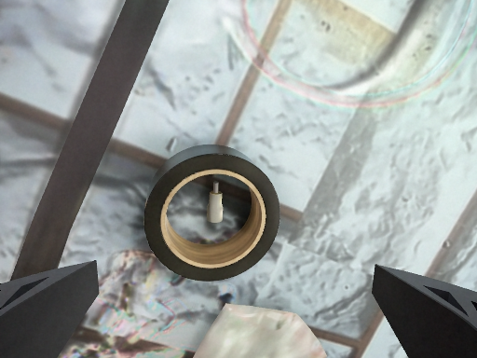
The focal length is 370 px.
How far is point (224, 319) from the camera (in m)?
0.171
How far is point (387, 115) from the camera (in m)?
0.178
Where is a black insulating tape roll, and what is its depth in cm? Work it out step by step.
Location: (240, 254)
Endpoints: (161, 166), (257, 262)
Span in pixels = √((257 - 161)² + (262 - 166)²) = 136 px
Physical span ≈ 5.9 cm
Distance from the camera = focal length · physical span / span in pixels = 370 · 5.9 / 136 = 16.1 cm
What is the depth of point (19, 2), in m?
0.138
